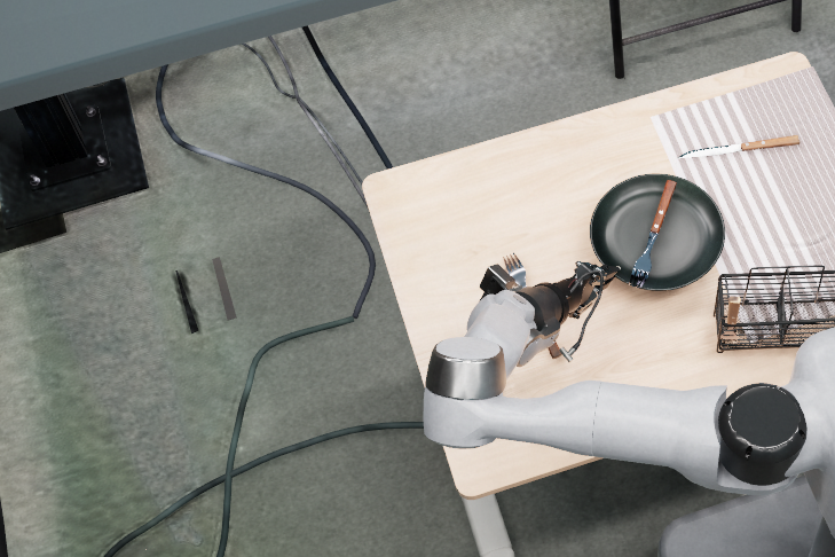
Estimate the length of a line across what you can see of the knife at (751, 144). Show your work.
Actual size ~ 19.6 cm
Endpoints: (681, 154), (798, 139)
Apparent size = sqrt((798 - 681)**2 + (154 - 139)**2) = 118 px
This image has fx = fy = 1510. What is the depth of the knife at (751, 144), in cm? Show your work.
Depth = focal length * actual size / apparent size = 1510 * 19.6 / 118 = 250.8 cm
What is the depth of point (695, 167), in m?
2.519
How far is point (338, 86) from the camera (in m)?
3.350
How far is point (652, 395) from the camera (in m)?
1.725
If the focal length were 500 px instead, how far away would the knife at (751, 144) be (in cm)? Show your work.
Depth = focal length * actual size / apparent size = 500 * 19.6 / 118 = 83.1 cm
